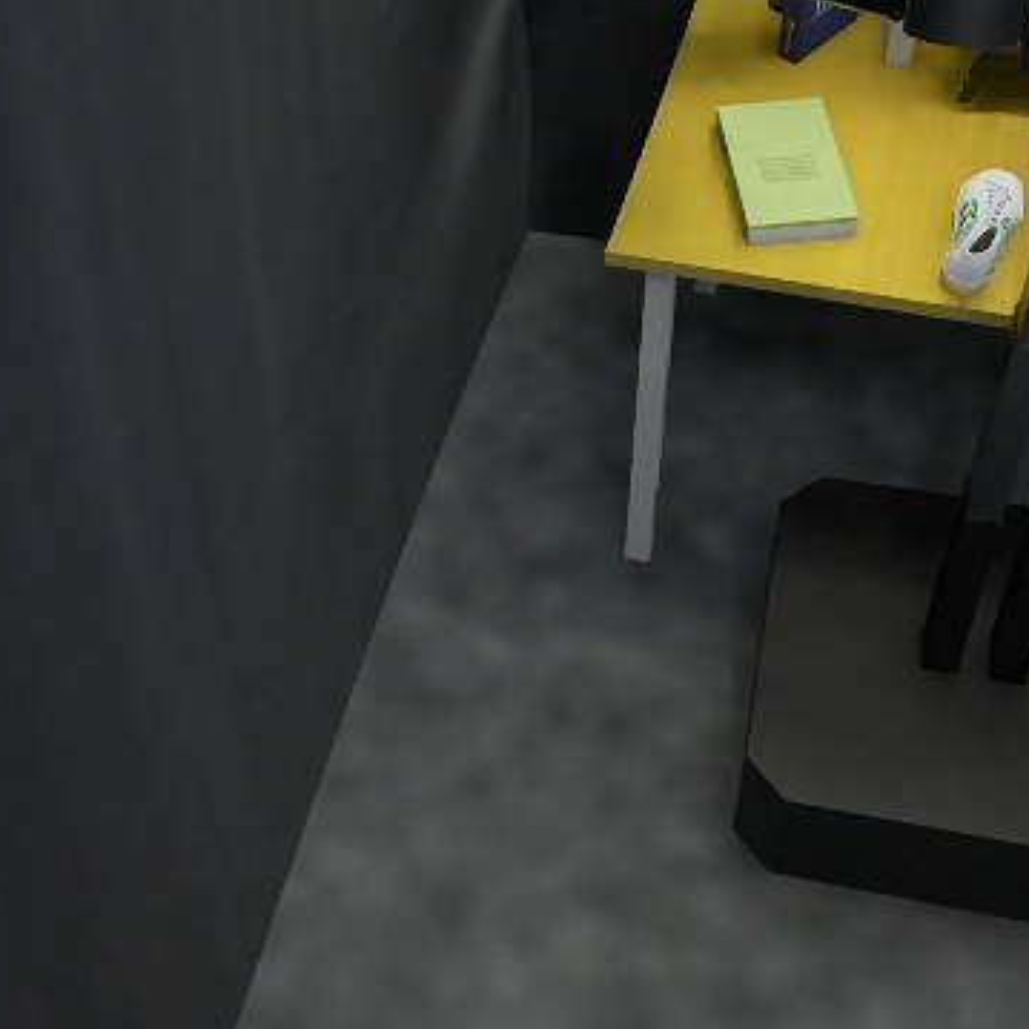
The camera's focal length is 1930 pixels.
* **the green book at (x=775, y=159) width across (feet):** 0.5
